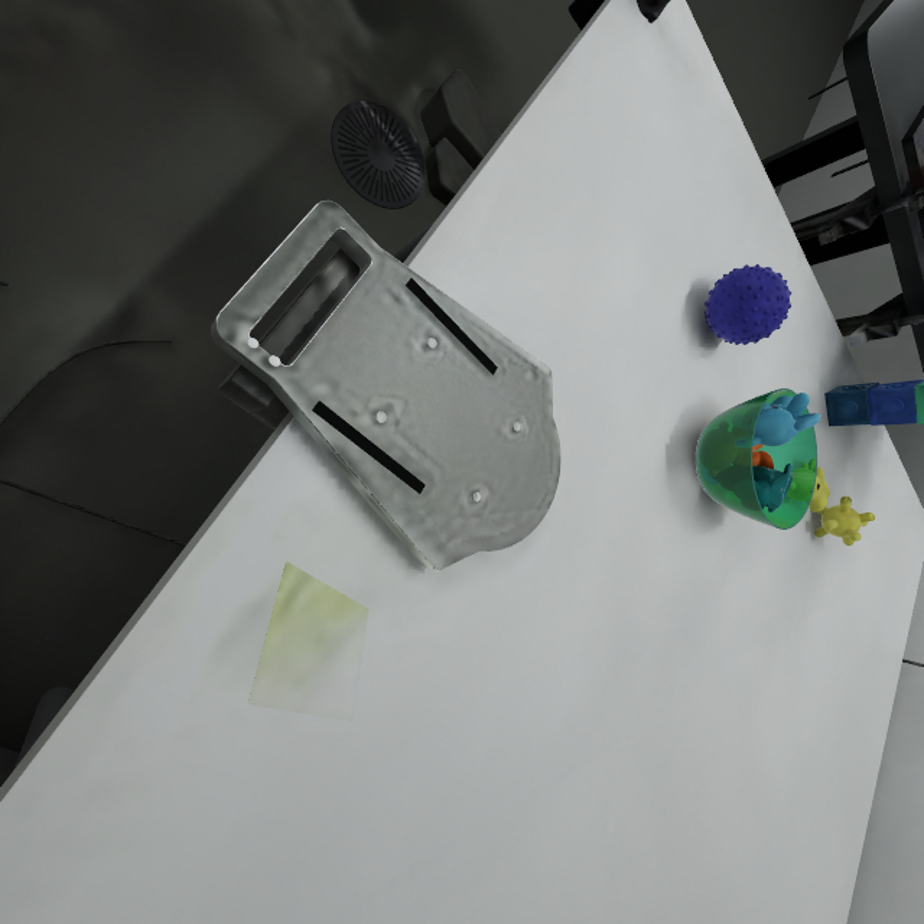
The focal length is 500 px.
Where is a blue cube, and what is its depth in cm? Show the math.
Pixel: (885, 397)
Edge pixels: (895, 382), (897, 424)
Size in the image = sqrt((897 - 895)**2 + (424 - 382)**2) = 42 px
Actual size ~ 6.1 cm
Distance from the camera = focal length * actual size / size in the image = 500 * 6.1 / 42 = 72.6 cm
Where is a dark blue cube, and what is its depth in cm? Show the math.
Pixel: (851, 403)
Edge pixels: (851, 385), (855, 425)
Size in the image = sqrt((855 - 851)**2 + (425 - 385)**2) = 40 px
Actual size ~ 6.2 cm
Distance from the camera = focal length * actual size / size in the image = 500 * 6.2 / 40 = 77.5 cm
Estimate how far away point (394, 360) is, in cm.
34.2
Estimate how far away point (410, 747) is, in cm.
37.3
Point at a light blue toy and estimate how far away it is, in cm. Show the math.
Pixel: (776, 417)
Edge pixels: (753, 436), (809, 402)
Size in the image = sqrt((809 - 753)**2 + (436 - 402)**2) = 66 px
Actual size ~ 7.0 cm
Distance from the camera = focal length * actual size / size in the image = 500 * 7.0 / 66 = 53.0 cm
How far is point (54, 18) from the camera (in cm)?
83.1
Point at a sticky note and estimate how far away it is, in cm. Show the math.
Pixel: (306, 654)
Edge pixels: (300, 712), (323, 582)
Size in the image = sqrt((323 - 300)**2 + (712 - 582)**2) = 132 px
Actual size ~ 8.5 cm
Distance from the camera = focal length * actual size / size in the image = 500 * 8.5 / 132 = 32.2 cm
